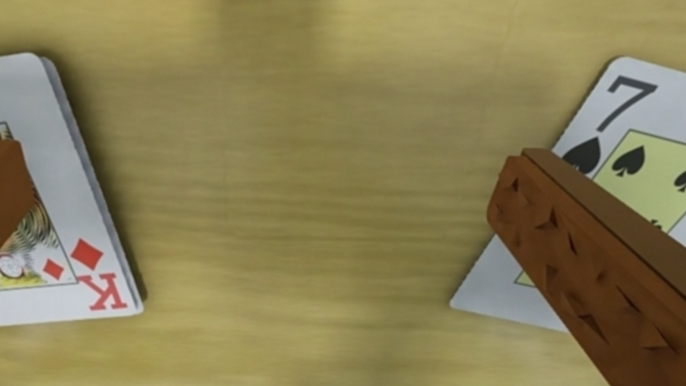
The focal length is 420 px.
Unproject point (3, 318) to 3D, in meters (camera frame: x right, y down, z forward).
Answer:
(-0.109, 0.041, 0.120)

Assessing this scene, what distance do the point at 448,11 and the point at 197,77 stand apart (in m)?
0.06

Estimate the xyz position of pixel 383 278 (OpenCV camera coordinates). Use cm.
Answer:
(1.0, 2.5, 14.5)

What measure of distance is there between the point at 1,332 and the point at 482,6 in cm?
18.2

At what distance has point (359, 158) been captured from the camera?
0.12 metres

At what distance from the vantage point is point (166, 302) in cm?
13.7

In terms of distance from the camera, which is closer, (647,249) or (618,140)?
(647,249)

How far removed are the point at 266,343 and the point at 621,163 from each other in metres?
0.12

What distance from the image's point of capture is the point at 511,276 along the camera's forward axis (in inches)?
5.87

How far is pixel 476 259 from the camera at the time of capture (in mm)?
145

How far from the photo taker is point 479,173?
126 millimetres

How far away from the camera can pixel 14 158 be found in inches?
2.04

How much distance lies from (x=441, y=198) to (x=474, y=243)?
0.81 inches

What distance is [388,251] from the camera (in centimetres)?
13.8

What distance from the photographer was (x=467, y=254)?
14.4cm

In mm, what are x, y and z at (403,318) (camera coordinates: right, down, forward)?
(17, 40, 157)

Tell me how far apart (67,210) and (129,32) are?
0.172 ft

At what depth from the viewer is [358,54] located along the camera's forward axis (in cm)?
10.0

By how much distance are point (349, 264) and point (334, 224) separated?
0.67 inches

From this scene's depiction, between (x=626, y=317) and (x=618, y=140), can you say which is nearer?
(x=626, y=317)
